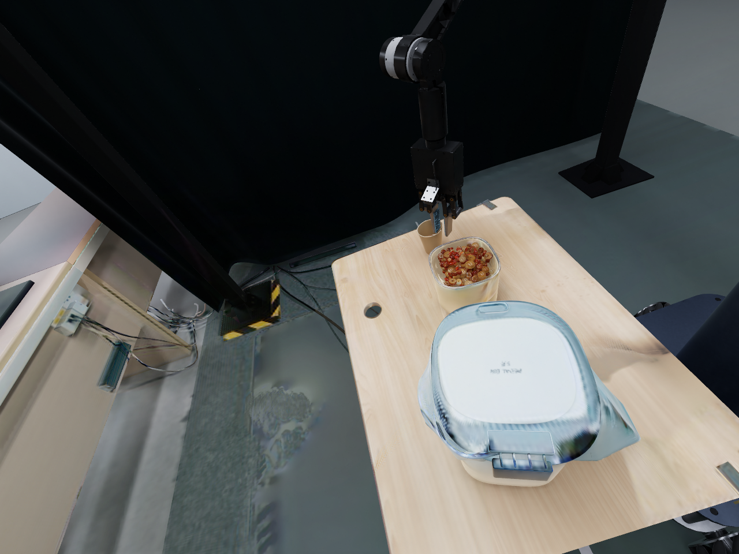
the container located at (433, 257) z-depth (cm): 76
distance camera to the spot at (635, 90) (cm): 144
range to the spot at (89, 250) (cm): 137
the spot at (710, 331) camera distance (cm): 64
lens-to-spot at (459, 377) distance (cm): 42
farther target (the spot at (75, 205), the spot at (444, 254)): spot at (75, 205)
